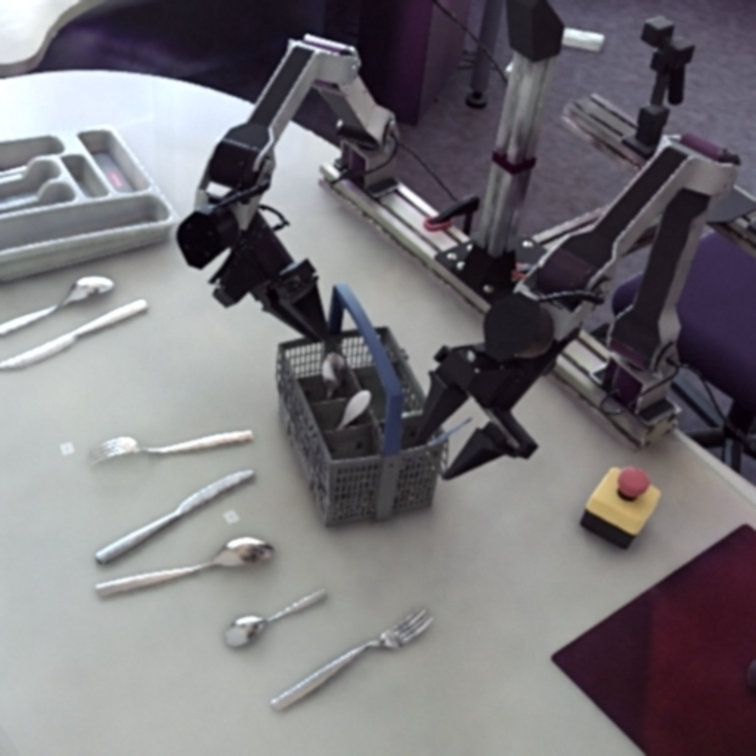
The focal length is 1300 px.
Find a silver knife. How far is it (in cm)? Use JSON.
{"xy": [16, 361], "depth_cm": 173.2}
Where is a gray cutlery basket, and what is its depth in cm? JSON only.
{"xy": [310, 418], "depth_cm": 153.8}
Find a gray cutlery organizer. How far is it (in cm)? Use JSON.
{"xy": [62, 194], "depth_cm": 196.5}
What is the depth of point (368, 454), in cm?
157.7
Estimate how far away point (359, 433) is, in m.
1.557
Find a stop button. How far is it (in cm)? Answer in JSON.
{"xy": [626, 504], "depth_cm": 157.0}
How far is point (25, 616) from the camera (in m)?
1.441
